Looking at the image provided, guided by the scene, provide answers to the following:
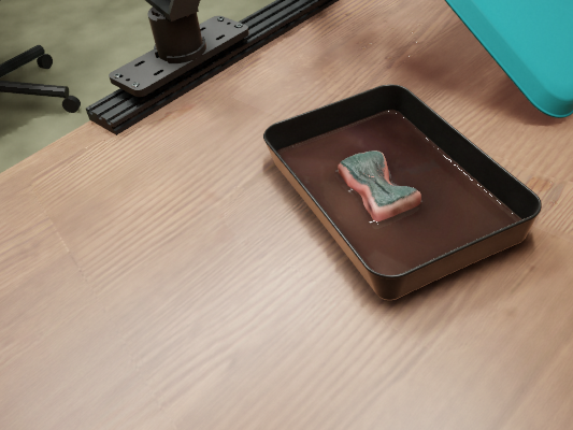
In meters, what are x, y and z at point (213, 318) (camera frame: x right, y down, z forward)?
(-0.067, 0.095, 0.612)

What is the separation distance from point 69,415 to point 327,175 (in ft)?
1.158

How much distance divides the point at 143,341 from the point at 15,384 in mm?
113

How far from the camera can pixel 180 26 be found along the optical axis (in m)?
0.849

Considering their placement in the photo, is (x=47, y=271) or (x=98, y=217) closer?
(x=47, y=271)

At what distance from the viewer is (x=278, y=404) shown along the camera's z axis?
0.539m

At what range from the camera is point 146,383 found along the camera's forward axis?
56.8 cm

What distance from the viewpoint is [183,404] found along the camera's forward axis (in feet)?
1.799

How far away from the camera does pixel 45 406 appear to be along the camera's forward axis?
561 millimetres

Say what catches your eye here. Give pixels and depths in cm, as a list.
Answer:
- dark tray [453, 180]: 70.2 cm

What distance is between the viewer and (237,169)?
2.528 ft

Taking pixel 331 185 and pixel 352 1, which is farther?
pixel 352 1

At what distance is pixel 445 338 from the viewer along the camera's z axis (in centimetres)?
57.0

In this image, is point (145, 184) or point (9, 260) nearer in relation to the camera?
point (9, 260)

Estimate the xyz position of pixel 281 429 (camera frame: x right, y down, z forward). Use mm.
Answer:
(-4, 168, 523)

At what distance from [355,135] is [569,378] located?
0.364m

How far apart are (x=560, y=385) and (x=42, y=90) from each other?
2.061 m

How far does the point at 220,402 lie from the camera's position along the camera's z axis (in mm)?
546
